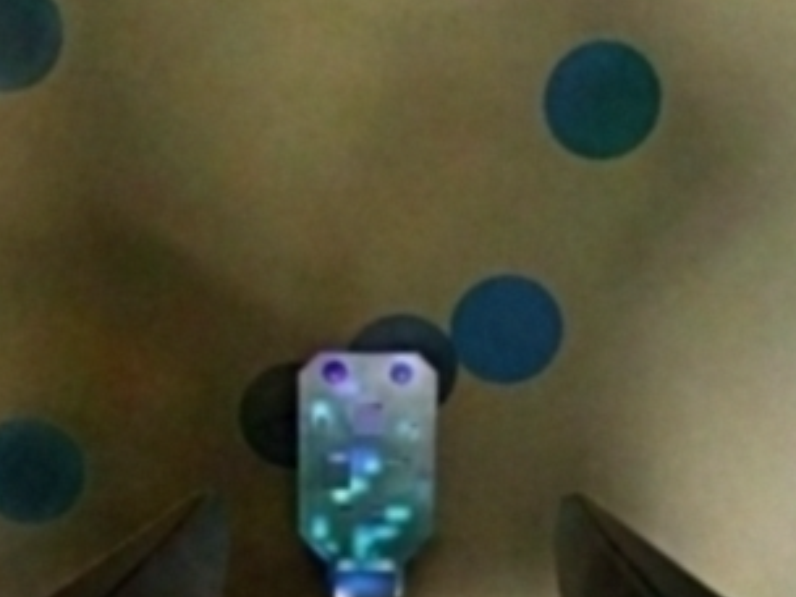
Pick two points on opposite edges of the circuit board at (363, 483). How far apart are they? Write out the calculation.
True size ≈ 2.1 cm
Edges: (299, 483), (434, 483)
Size in pixels = 434 - 299 = 135 px
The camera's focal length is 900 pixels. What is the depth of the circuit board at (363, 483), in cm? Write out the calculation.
Distance = focal length × true size / size in pixels = 900 × 2.1 / 135 = 14.0 cm
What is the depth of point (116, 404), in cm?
13.5
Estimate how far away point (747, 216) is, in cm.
13.3
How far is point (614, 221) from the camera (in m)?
0.133
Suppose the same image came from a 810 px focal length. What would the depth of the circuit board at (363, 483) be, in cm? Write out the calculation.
Distance = focal length × true size / size in pixels = 810 × 2.1 / 135 = 12.6 cm
